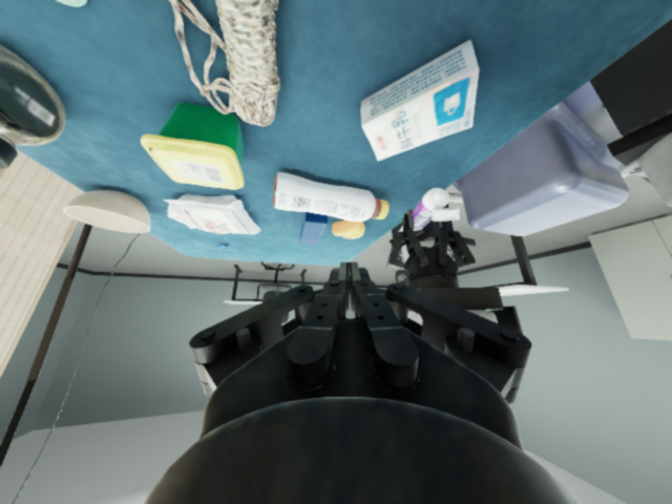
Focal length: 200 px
- What two moves in the plane normal to the approach direction would put the TCP in line with the white bottle near (291, 191)?
- 4 inches to the left, 3 inches up
- Aligning with the beige braided rope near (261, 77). Lateral correction? Vertical correction?
- 3 inches to the left, 6 inches up
- camera image wise should i go up or down to be aiming at the yellow lidded green box near (192, 114)
- Up
- Determine the left-right offset of the white snack bag near (194, 210) from the fingertips.
- 13 inches to the left
- How far in the gripper's pointing direction does the beige braided rope lie beyond the fingertips?
- 3 inches
- In the left-right direction, how far is the spot at (11, 113) from the fingers?
- 12 inches to the left
- Would the gripper have to move left or right to meet the yellow lidded green box near (192, 114)?
- Left
